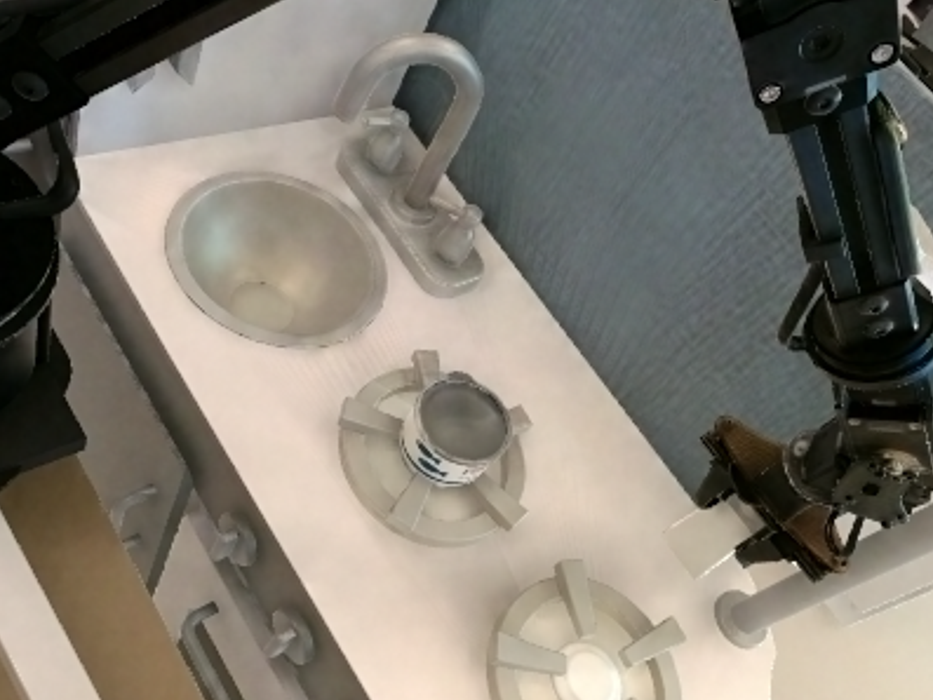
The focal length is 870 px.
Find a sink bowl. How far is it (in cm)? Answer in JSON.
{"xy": [271, 287], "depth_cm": 68.1}
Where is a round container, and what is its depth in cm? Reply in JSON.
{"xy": [459, 416], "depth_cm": 53.9}
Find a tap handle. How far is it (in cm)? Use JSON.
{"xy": [457, 233], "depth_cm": 64.1}
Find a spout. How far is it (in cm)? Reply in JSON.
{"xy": [417, 45], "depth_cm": 53.8}
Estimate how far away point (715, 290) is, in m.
0.57
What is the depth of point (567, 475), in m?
0.61
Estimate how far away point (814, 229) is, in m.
0.28
